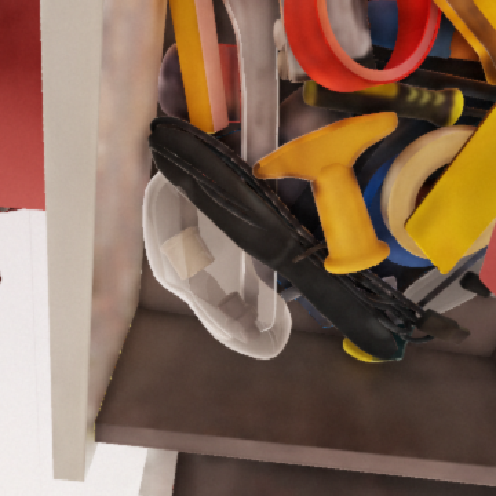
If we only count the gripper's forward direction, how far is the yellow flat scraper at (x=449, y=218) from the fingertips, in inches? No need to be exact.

5 inches.

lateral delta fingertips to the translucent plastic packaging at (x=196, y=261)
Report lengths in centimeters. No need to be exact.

Left by 3 centimeters.

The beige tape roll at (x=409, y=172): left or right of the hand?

Right.

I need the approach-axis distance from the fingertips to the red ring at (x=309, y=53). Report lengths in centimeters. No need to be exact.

14 centimeters.

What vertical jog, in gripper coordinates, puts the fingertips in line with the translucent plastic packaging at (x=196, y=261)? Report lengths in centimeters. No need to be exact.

Down by 9 centimeters.

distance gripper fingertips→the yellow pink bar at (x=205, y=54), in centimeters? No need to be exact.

16 centimeters.

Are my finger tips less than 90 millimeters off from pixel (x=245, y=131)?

Nope.

